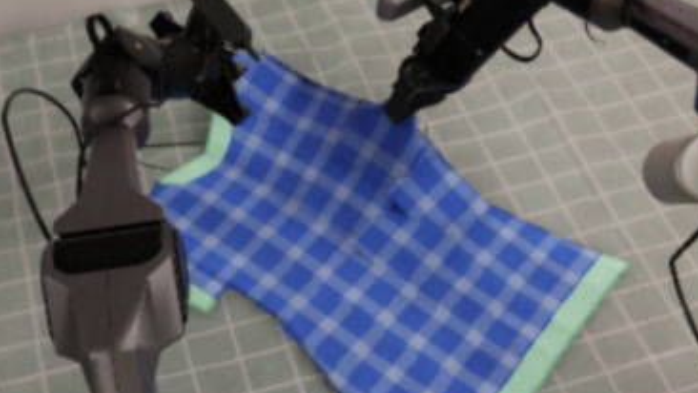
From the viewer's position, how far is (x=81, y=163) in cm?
77.1

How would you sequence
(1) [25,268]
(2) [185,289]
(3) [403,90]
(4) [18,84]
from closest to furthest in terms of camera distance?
1. (2) [185,289]
2. (3) [403,90]
3. (1) [25,268]
4. (4) [18,84]

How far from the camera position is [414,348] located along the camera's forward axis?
3.179 feet

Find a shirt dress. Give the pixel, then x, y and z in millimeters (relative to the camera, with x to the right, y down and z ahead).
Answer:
[431,310], at (82, 113, 996)

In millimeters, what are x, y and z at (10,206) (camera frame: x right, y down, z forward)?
(-370, 11, 1077)

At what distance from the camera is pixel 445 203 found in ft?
3.445

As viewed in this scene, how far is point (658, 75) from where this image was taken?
1.211 metres

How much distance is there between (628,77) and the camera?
47.58 inches

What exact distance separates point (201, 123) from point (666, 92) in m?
0.543

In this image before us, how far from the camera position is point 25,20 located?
48.92 inches

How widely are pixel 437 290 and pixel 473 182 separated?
155 millimetres

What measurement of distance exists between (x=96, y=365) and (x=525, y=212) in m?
0.574

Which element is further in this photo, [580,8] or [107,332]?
[580,8]

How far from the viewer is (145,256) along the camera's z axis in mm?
685

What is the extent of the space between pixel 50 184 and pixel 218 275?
0.233 m

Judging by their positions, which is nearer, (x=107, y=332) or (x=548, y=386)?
(x=107, y=332)

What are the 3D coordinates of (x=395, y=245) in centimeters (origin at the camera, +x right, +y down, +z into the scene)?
(4.8, 5.0, 103.3)

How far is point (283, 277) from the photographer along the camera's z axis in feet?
3.340
